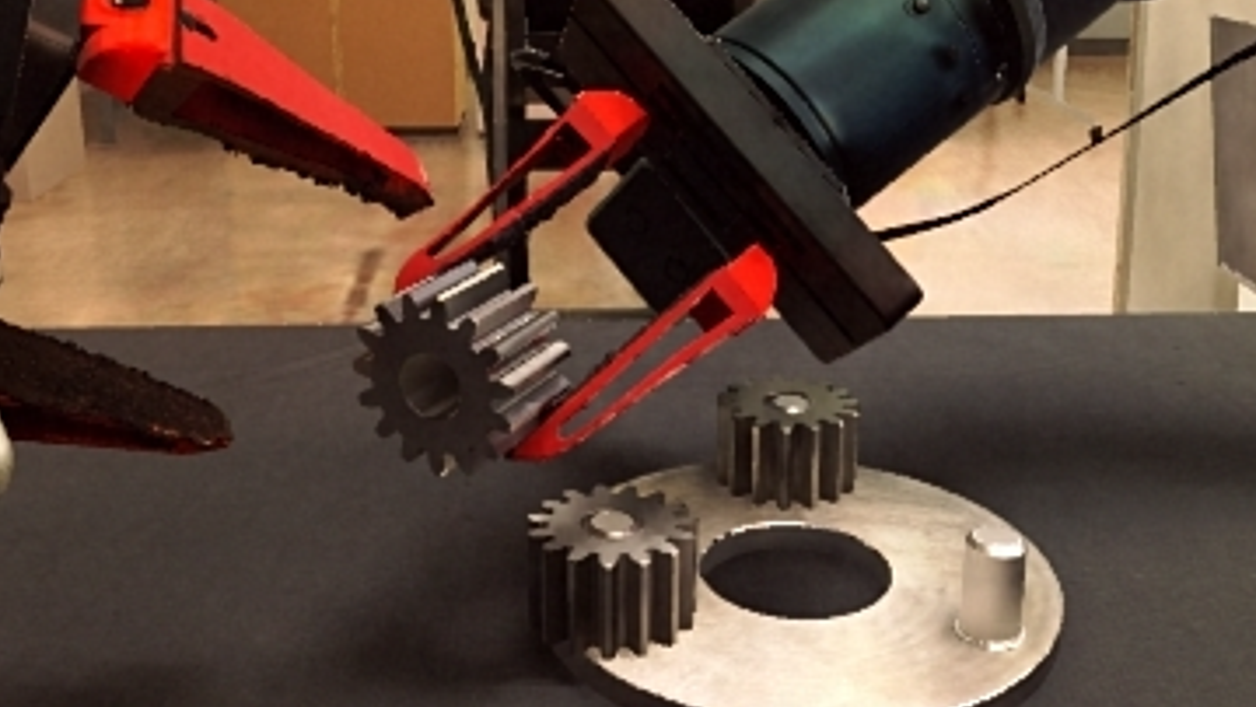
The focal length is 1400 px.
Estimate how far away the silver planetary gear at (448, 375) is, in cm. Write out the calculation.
Physical span ≈ 4.4 cm
Endpoints: (384, 412), (555, 314)
Apparent span = √((555 - 384)² + (412 - 314)²) = 197 px
Distance = focal length · physical span / apparent span = 1400 · 4.4 / 197 = 31.3 cm
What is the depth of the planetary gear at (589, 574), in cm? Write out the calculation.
Physical span ≈ 4.1 cm
Endpoints: (528, 574), (695, 574)
Apparent span = 695 - 528 = 167 px
Distance = focal length · physical span / apparent span = 1400 · 4.1 / 167 = 34.4 cm
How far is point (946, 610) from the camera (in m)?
0.353
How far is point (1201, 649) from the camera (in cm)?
35.0
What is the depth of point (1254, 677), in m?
0.339
